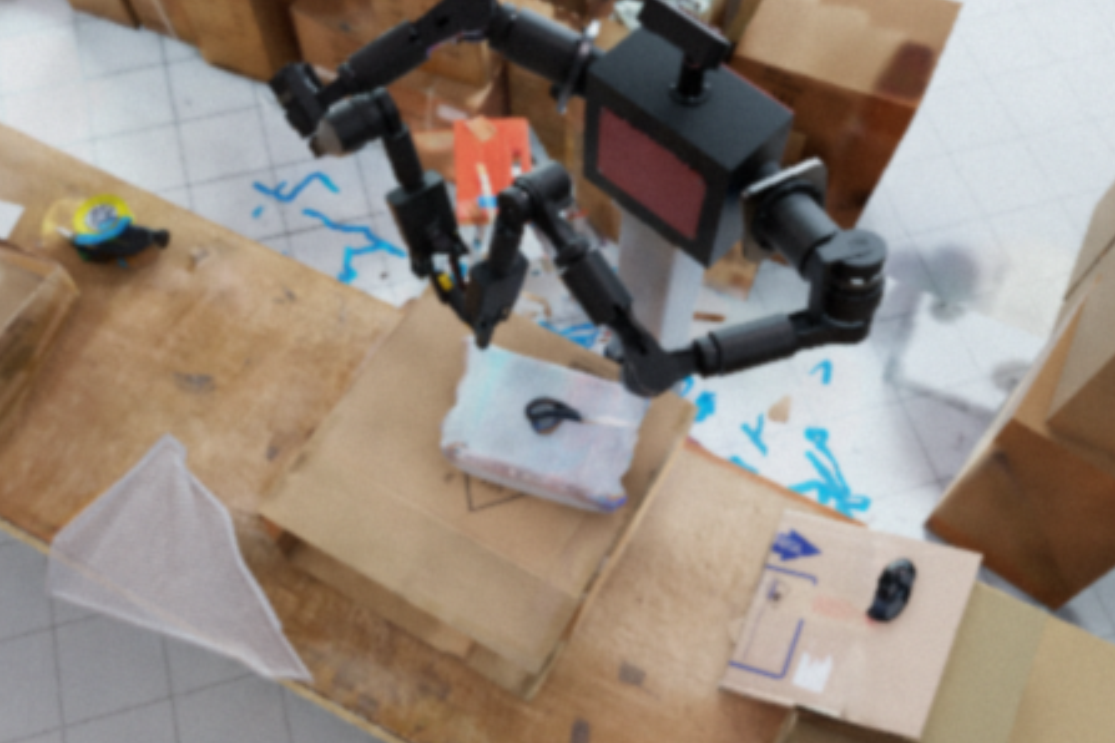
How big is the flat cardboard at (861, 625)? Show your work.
Actual span ≈ 38.2 cm
Opposite edges: (753, 598), (949, 647)
Apparent span = √((949 - 753)² + (647 - 598)²) = 202 px
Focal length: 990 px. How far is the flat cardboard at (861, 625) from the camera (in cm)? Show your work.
Depth = focal length · actual span / apparent span = 990 · 38.2 / 202 = 187.2 cm
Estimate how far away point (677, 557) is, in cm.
205.7
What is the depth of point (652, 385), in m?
1.474
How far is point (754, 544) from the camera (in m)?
2.072
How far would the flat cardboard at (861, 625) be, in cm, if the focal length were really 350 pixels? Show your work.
Depth = focal length · actual span / apparent span = 350 · 38.2 / 202 = 66.2 cm
